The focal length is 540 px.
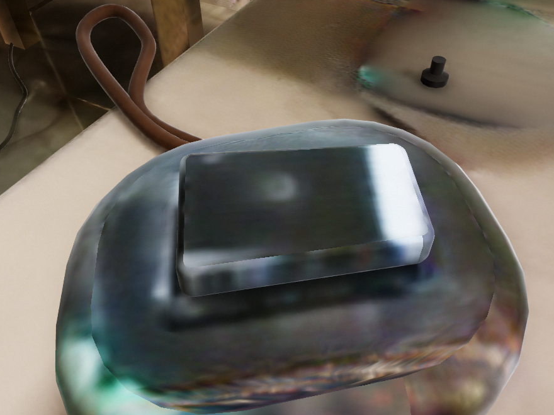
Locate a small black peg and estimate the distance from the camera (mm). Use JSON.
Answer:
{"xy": [432, 80], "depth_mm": 159}

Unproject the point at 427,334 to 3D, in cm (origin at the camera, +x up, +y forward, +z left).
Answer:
(-1.5, 6.4, -1.8)

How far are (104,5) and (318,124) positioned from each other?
0.130 m

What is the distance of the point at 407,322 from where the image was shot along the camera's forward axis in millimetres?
65

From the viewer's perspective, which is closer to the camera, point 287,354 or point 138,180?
point 287,354

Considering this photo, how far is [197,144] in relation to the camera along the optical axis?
0.090 metres

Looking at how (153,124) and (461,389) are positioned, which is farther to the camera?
(153,124)

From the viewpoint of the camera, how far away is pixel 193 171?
0.074 meters

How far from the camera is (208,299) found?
0.222ft

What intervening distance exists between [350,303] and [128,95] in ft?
0.353

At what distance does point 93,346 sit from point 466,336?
44 mm

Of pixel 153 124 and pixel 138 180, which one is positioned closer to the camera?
pixel 138 180

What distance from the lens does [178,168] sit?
0.278ft

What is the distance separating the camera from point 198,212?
2.71 inches

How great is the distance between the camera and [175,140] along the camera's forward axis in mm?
137

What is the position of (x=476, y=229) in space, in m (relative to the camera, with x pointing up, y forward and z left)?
(-0.003, 0.076, -0.028)

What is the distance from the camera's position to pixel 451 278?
0.230 ft

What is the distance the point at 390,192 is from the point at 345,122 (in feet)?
0.084
